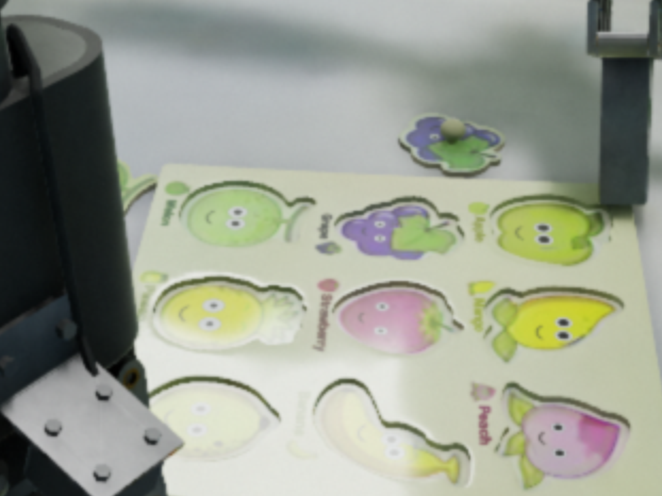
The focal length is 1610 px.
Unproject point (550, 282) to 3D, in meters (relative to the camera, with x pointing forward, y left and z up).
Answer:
(0.702, -0.096, -0.015)

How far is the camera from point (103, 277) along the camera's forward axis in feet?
1.278

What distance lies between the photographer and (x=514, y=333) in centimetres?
67.7

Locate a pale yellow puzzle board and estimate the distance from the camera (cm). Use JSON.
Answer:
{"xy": [443, 365], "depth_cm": 65.3}

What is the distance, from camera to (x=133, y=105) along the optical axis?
83.2 centimetres

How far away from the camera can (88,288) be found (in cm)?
38.7

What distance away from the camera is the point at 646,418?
0.626 m

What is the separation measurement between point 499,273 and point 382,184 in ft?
0.286

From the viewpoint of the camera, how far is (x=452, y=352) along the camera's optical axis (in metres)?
0.660

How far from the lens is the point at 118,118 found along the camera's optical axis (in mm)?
821

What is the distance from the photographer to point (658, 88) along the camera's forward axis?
2.817 feet

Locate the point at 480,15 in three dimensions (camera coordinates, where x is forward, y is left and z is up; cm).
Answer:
(92.5, -8.6, 13.3)

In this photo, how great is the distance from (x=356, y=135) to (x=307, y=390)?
208 millimetres

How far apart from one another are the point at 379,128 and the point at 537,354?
19.9 centimetres
